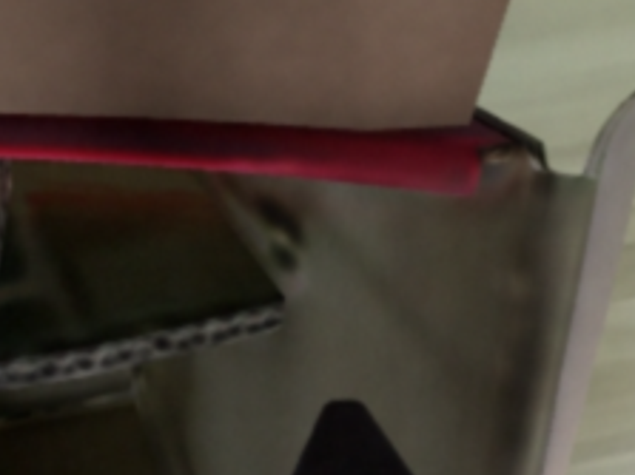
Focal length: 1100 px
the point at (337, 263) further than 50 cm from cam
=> No
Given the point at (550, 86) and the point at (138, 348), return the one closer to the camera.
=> The point at (138, 348)
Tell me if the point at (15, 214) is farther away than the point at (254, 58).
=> Yes
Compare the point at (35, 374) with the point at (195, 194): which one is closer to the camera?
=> The point at (35, 374)
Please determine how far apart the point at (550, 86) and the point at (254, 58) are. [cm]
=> 33.0 cm
